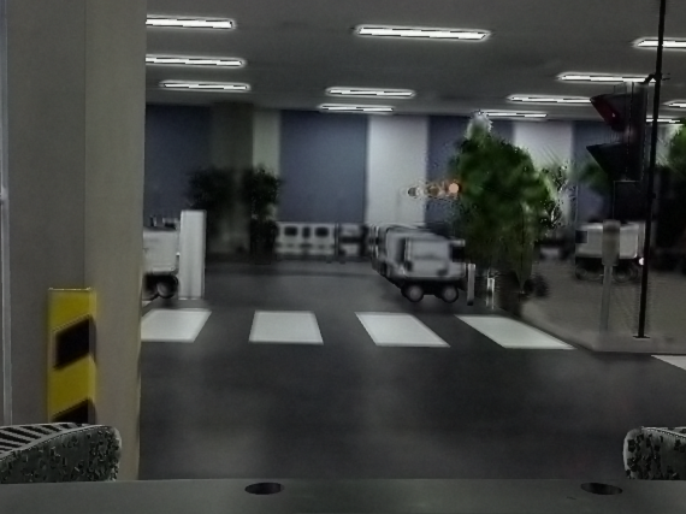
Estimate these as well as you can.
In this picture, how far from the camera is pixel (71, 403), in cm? 201.9
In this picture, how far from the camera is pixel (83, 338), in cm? 201.2
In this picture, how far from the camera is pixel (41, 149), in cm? 199.4
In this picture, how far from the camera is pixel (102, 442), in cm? 16.0
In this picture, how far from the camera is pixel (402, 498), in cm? 6.4
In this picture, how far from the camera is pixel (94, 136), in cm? 208.2
